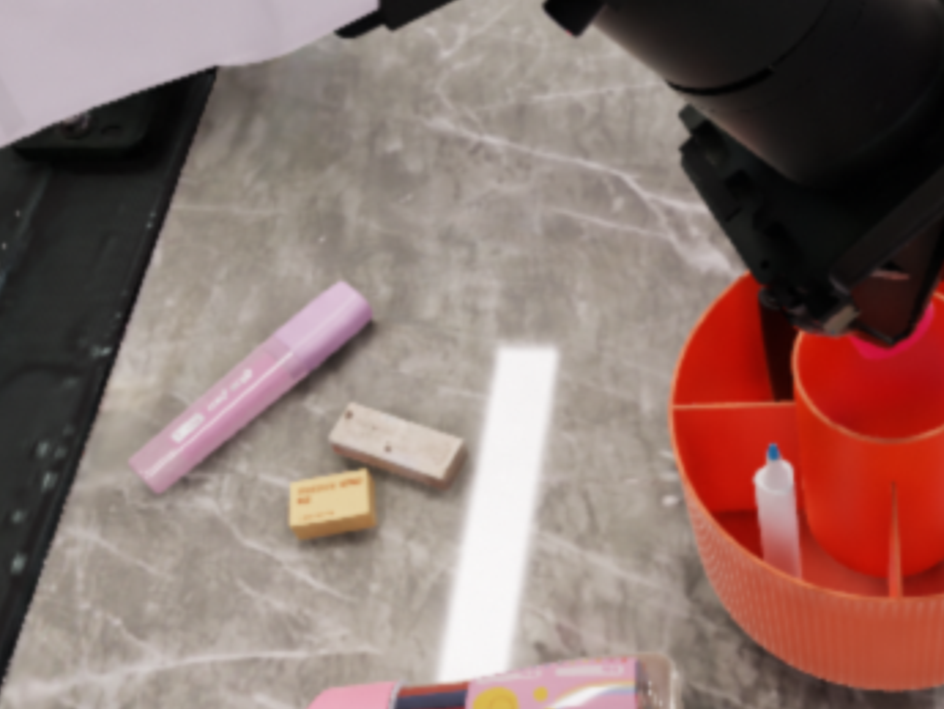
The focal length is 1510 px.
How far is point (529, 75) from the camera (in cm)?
74.6
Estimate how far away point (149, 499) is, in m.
0.630
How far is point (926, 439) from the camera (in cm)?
47.2
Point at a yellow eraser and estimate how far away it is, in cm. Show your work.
Pixel: (343, 510)
Edge pixels: (290, 512), (374, 497)
Span in the image = sqrt((374 - 290)^2 + (512 - 497)^2) = 85 px
Physical span ≈ 3.4 cm
Distance from the camera = focal length * physical span / span in the image = 1510 * 3.4 / 85 = 60.4 cm
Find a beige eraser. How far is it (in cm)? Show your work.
Pixel: (400, 453)
Edge pixels: (336, 424), (462, 468)
Span in the image = sqrt((462 - 336)^2 + (468 - 424)^2) = 133 px
Physical span ≈ 5.7 cm
Distance from the camera = focal length * physical span / span in the image = 1510 * 5.7 / 133 = 64.7 cm
